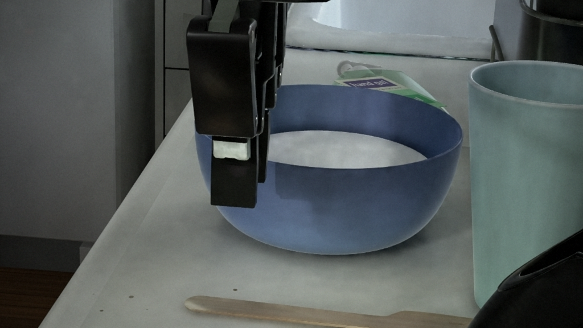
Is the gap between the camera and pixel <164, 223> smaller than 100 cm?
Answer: yes
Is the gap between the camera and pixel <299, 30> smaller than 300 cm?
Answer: yes
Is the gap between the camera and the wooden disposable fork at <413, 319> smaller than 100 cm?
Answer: yes
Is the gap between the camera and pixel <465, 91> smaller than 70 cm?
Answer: no
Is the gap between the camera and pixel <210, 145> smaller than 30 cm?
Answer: no
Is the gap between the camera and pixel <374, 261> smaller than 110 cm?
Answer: yes
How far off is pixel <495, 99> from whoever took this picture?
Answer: Around 52.8 cm.
